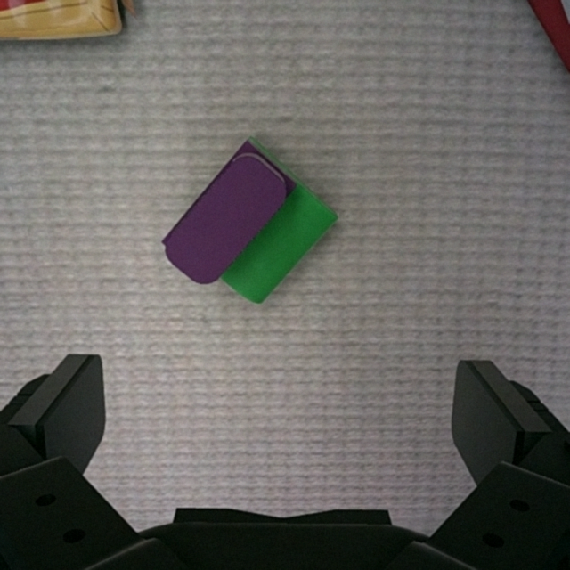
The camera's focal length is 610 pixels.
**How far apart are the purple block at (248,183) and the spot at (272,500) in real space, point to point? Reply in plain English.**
It's about 222 mm.

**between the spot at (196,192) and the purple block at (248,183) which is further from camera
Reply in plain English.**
The spot at (196,192), by depth.

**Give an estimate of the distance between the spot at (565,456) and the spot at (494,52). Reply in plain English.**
I get 277 mm.

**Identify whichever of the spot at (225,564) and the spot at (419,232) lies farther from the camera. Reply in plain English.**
The spot at (419,232) is further away.

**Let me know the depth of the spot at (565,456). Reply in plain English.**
The depth is 101 mm.

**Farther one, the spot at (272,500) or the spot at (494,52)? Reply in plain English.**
Looks like the spot at (272,500).

